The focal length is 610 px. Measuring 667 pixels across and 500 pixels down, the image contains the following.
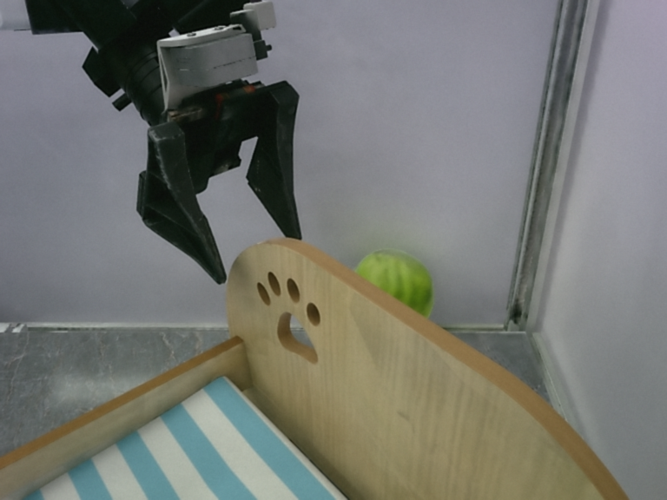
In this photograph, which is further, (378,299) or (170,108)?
(170,108)

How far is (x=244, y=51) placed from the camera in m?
0.380

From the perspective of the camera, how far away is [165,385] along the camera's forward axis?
49.3 centimetres

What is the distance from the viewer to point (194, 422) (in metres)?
0.490

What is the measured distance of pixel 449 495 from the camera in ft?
1.212

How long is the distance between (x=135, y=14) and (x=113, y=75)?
2.32 inches

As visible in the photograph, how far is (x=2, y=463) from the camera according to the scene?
0.429m

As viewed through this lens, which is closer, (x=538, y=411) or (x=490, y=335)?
(x=538, y=411)

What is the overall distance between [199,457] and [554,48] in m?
0.493

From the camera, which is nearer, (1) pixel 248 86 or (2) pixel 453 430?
(2) pixel 453 430

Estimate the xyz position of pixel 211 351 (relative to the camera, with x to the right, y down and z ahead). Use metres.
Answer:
(-0.104, 0.087, 0.523)

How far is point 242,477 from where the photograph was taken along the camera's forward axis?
448mm

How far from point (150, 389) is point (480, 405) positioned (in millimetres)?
281

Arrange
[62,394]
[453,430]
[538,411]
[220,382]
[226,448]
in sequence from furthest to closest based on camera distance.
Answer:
[62,394] → [220,382] → [226,448] → [453,430] → [538,411]

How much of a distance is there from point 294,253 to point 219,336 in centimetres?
35.4

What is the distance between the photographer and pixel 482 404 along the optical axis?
31.4 centimetres

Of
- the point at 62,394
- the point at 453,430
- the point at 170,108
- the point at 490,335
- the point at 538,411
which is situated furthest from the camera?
the point at 490,335

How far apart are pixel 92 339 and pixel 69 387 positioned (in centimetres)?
7.7

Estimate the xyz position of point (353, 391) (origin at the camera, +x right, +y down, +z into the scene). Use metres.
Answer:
(0.013, 0.096, 0.415)

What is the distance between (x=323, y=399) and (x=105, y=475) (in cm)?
17.2

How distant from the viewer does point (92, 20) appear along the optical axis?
0.428m

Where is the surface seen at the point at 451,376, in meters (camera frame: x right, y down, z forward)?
(0.063, 0.067, 0.325)

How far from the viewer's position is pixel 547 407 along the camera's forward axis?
0.293m
